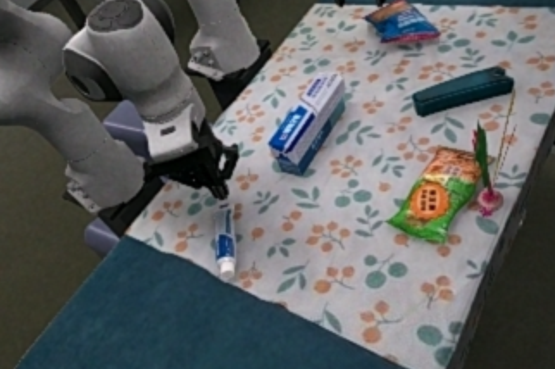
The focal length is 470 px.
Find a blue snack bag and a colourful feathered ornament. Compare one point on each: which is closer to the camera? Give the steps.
Blue snack bag: pixel (397, 23), depth ≈ 110.9 cm
Colourful feathered ornament: pixel (485, 200), depth ≈ 77.6 cm
Depths: 77.6 < 110.9
Answer: colourful feathered ornament
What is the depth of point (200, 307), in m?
0.843
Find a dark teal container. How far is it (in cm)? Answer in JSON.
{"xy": [442, 92], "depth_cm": 92.6}
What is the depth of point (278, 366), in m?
0.728
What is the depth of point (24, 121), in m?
0.863
